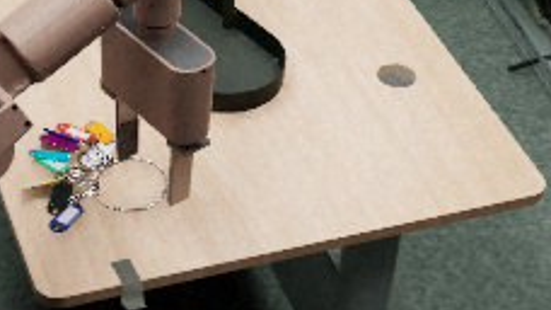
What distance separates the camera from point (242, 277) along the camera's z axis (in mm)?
2523

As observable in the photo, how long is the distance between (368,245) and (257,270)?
79.5 cm

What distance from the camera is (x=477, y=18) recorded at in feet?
10.33

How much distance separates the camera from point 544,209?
2.71m

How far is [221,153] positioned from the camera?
1751mm

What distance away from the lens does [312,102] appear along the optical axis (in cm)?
183.5

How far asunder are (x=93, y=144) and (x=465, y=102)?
18.03 inches

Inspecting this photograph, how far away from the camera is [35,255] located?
63.15 inches

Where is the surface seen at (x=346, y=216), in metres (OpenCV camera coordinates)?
(0.079, 0.068, 1.684)

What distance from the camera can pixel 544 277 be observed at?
8.440ft

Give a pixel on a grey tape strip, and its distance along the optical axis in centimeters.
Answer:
(124,267), 159.9 centimeters

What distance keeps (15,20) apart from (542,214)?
5.025 ft

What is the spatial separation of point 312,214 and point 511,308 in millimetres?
917

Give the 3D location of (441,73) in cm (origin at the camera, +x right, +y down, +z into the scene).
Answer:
(20.8, -10.2, 189.9)

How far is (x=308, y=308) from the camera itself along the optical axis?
2046mm
